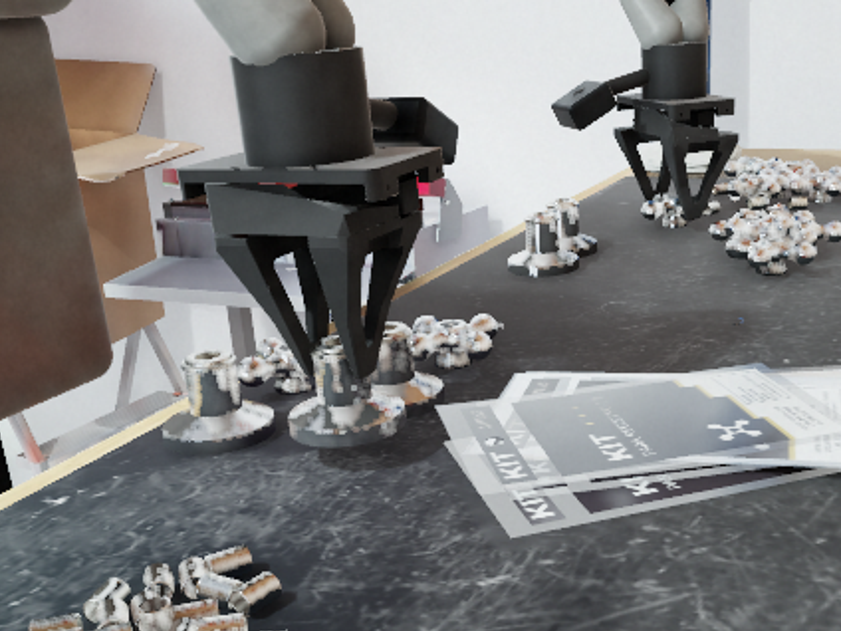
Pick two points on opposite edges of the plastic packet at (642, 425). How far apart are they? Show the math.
Actual span ≈ 18.3 cm
Edges: (458, 450), (821, 402)
Span in pixels = √((821 − 458)² + (450 − 402)²) = 366 px
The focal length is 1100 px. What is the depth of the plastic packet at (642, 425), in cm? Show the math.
Distance = focal length × actual span ÷ span in pixels = 1100 × 18.3 ÷ 366 = 55.0 cm
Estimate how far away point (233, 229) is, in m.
0.480
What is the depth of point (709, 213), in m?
1.046
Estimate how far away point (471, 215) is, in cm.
169.7
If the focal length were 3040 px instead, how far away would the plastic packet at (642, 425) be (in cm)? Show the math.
Distance = focal length × actual span ÷ span in pixels = 3040 × 18.3 ÷ 366 = 152.0 cm
